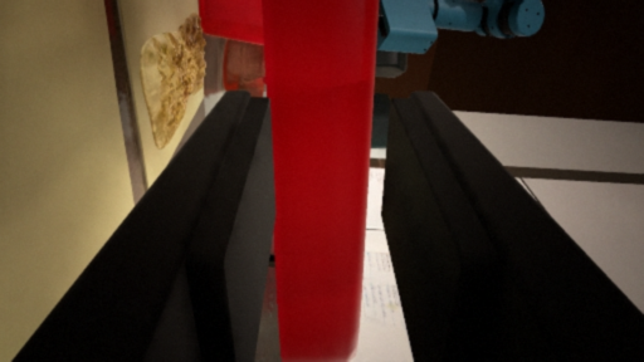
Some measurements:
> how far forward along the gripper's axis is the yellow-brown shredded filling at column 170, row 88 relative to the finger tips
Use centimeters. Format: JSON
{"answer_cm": 31.1}
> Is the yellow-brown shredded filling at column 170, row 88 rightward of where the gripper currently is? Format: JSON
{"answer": false}
